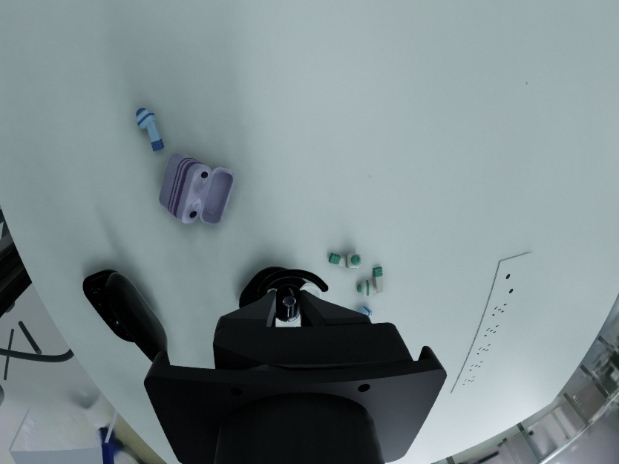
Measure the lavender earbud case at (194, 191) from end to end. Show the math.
Physical span ≈ 5.5 cm
Edge pixels: (162, 181), (227, 202)
Apparent span = √((227 − 162)² + (202 − 181)²) = 68 px
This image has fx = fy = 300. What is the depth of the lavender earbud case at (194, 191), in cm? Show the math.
Distance from the camera = focal length × physical span ÷ apparent span = 300 × 5.5 ÷ 68 = 24.3 cm
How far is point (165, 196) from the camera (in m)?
0.225
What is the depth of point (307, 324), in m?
0.168
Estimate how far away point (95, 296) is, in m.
0.266
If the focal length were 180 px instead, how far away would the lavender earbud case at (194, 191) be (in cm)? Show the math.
Distance from the camera = focal length × physical span ÷ apparent span = 180 × 5.5 ÷ 68 = 14.6 cm
